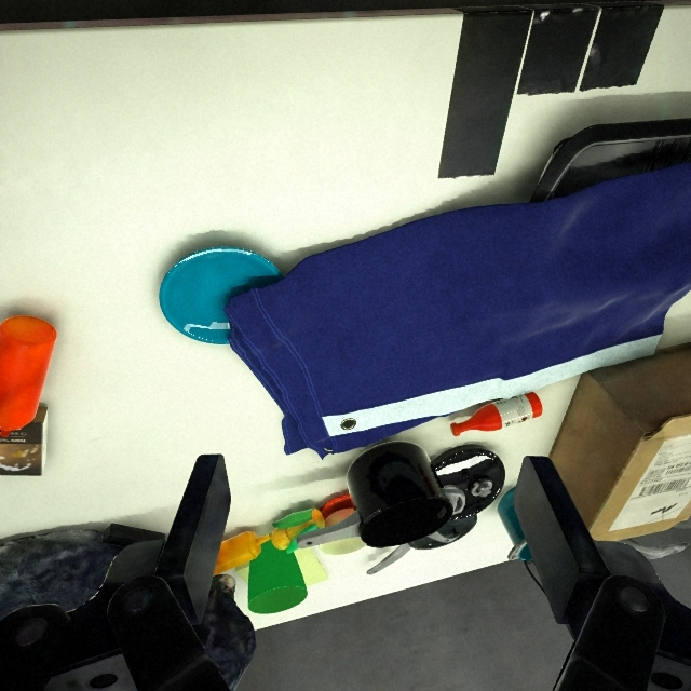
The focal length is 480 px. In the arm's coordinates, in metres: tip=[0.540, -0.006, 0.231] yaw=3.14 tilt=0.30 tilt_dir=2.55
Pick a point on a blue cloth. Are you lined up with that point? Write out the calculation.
Blue cloth: at (323, 325)
Going straight down, the gripper lands at: (268, 163)
Error right in the image: about 0.032 m
Error up in the image: about -0.145 m
Image right, in the arm's axes = (cos(yaw), sin(yaw)) = (cos(3.14), sin(3.14)) = (-1.000, 0.002)
Image up, in the arm's axes = (-sin(yaw), cos(yaw)) = (-0.002, -1.000)
Move = error right * image right + error up * image up = 0.032 * (-1.000, 0.002) + (-0.145) * (-0.002, -1.000) = (-0.032, 0.145) m
Goal = tip + move = (0.540, -0.006) + (-0.032, 0.145) = (0.508, 0.139) m
Distance to move = sqrt((-0.032)^2 + 0.145^2) = 0.148 m
Lined up (within 0.02 m)? 0.148 >= 0.02, so no
